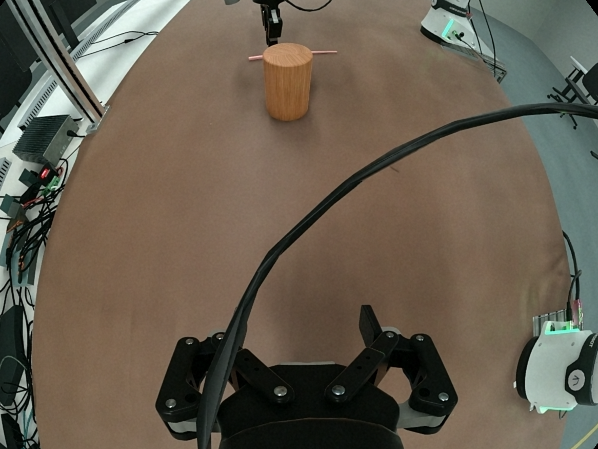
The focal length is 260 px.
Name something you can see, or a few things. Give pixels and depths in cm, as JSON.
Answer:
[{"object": "brown wooden cup", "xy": [278, 75], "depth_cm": 35.3}]

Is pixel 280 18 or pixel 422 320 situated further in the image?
pixel 280 18

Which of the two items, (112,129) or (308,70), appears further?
(112,129)

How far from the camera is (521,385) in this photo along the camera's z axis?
0.27m

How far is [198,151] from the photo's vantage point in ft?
1.38

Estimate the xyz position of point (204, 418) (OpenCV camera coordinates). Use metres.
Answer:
(-0.038, 0.079, 0.078)

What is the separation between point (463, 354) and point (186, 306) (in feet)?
1.41

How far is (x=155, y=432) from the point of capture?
24.6 cm

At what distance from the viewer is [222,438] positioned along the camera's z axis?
0.07 metres

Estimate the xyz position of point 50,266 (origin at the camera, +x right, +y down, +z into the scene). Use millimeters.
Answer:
(-487, 80, 324)

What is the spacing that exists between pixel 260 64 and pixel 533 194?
0.73 metres

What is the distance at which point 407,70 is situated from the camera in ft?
1.81

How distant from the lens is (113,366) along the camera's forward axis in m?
0.28

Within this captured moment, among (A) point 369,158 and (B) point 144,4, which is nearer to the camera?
(A) point 369,158

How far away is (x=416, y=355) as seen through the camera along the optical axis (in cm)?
12.8

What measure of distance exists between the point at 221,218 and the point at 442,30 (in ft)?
3.02

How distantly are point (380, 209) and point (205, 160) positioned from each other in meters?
0.31

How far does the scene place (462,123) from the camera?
0.09m
